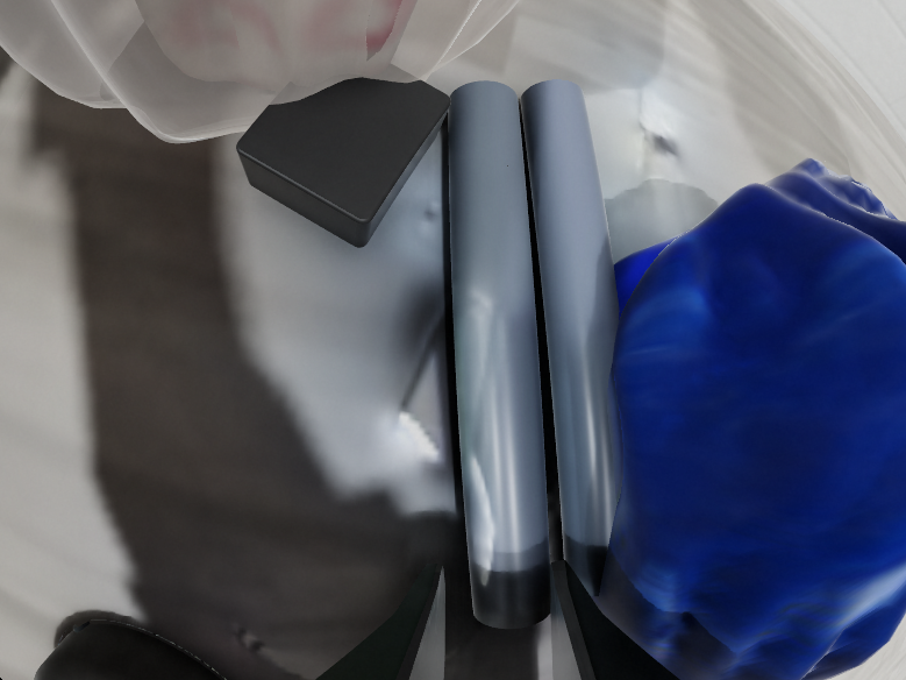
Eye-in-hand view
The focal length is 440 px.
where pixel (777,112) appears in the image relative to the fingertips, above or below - above
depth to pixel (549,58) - 17.1cm
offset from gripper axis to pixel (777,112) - right: 18.9cm, then up: 21.9cm
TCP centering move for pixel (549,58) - right: 2.1cm, then up: 19.6cm
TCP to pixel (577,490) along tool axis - 0.6cm
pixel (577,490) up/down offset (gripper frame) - up: 3.4cm
